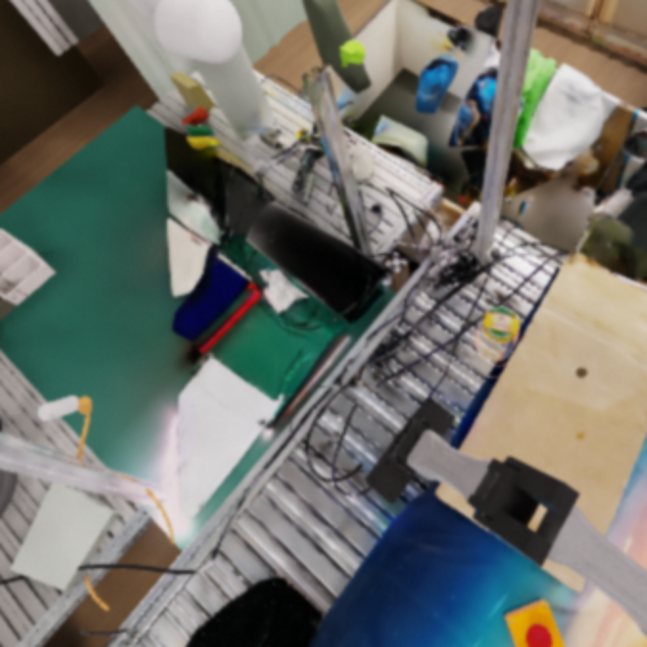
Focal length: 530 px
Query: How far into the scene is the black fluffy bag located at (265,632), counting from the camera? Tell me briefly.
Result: Estimated at 968 mm.
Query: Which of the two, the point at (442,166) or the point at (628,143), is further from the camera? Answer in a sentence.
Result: The farther one is the point at (442,166).
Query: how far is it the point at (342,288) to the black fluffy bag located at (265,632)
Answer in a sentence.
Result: My estimate is 619 mm.
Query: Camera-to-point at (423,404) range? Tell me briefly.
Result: Close to 1065 mm.
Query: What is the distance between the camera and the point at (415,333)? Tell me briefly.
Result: Roughly 1136 mm from the viewpoint.
